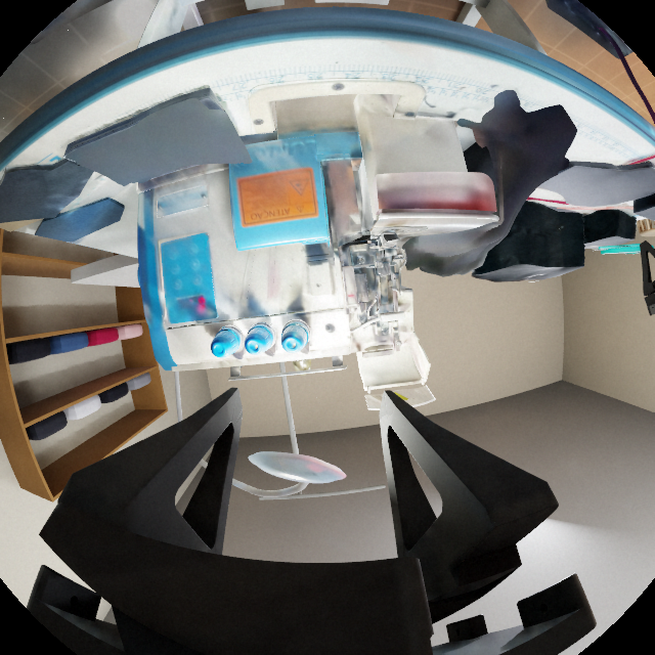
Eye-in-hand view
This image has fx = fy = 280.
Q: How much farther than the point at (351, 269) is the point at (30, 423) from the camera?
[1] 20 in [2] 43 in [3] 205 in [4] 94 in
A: 1
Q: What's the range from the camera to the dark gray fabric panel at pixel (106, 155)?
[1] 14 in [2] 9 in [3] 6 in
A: 3
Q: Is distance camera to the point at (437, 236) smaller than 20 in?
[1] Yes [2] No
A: 1
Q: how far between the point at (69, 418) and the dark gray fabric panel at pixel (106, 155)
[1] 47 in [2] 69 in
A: 2
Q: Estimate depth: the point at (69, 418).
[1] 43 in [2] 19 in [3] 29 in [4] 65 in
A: 1
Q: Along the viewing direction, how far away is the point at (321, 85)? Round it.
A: 6 in
